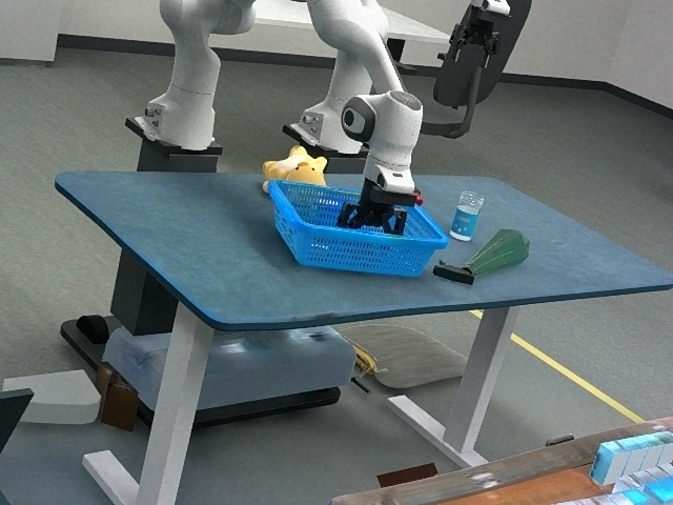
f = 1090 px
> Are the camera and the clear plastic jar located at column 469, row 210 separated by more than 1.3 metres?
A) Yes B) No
A)
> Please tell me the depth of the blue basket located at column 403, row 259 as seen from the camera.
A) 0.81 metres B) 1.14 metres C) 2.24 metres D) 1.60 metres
C)
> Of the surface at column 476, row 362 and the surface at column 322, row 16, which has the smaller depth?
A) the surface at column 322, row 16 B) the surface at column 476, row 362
A)
